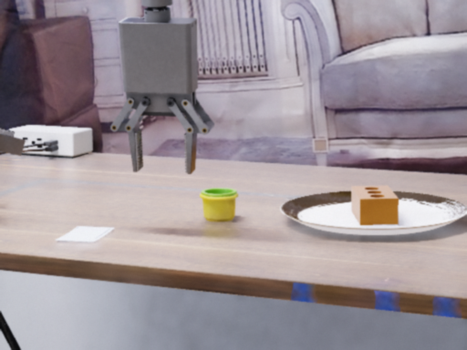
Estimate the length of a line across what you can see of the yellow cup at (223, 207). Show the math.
True size ≈ 4.4 cm
Edges: (203, 207), (235, 207)
Apparent size = 235 - 203 = 32 px
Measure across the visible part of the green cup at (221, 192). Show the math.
True size ≈ 5.0 cm
Edges: (201, 192), (236, 192)
Apparent size = 236 - 201 = 35 px
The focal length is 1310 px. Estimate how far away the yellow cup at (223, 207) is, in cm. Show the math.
Distance from the camera = focal length * true size / apparent size = 1310 * 4.4 / 32 = 180.1 cm
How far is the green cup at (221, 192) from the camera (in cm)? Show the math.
Distance from the camera = focal length * true size / apparent size = 1310 * 5.0 / 35 = 187.1 cm
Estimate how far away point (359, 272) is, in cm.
156.4
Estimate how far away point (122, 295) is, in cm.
329.4
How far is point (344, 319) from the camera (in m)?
3.06
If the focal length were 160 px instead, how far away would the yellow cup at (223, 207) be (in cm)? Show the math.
Distance from the camera = focal length * true size / apparent size = 160 * 4.4 / 32 = 22.0 cm
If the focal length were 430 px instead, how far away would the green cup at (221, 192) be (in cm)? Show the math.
Distance from the camera = focal length * true size / apparent size = 430 * 5.0 / 35 = 61.4 cm
